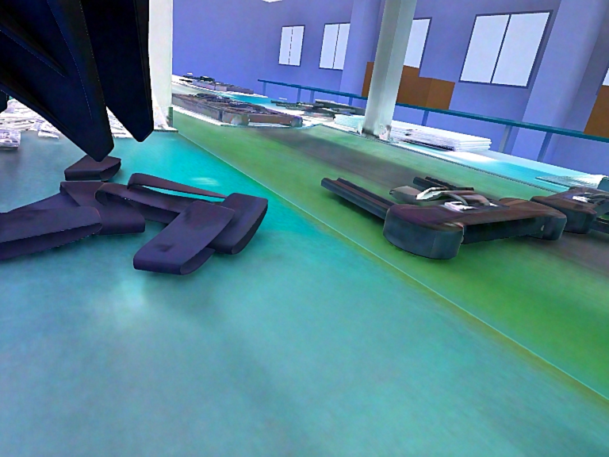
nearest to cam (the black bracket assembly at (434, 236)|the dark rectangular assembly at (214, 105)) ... The black bracket assembly.
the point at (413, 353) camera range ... 6.0 inches.
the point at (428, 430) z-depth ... 4.7 inches.
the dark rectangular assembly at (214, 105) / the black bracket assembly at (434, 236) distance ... 26.1 inches.
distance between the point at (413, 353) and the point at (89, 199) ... 7.6 inches.
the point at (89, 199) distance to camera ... 8.7 inches.
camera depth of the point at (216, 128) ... 25.8 inches.
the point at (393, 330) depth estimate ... 6.6 inches.
